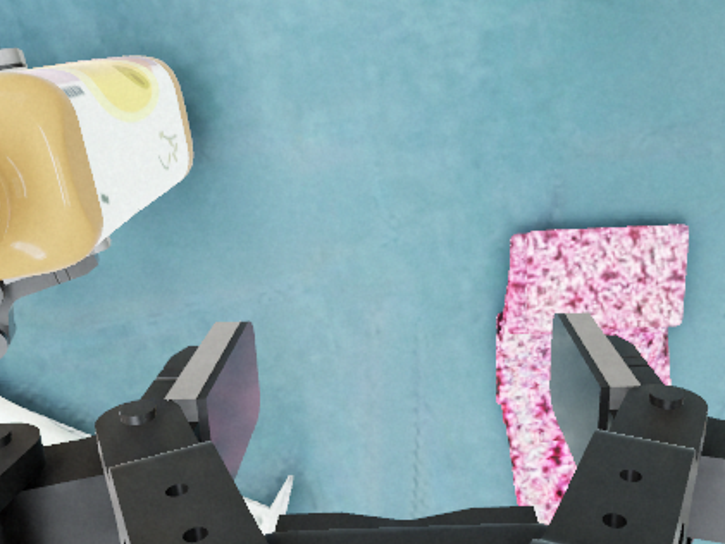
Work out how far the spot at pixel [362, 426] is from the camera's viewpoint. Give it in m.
0.438
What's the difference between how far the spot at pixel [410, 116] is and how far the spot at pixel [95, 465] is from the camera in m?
0.272
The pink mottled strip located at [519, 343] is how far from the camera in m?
0.410
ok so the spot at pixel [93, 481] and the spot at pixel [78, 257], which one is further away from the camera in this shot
spot at pixel [78, 257]
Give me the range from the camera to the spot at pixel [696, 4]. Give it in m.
0.358
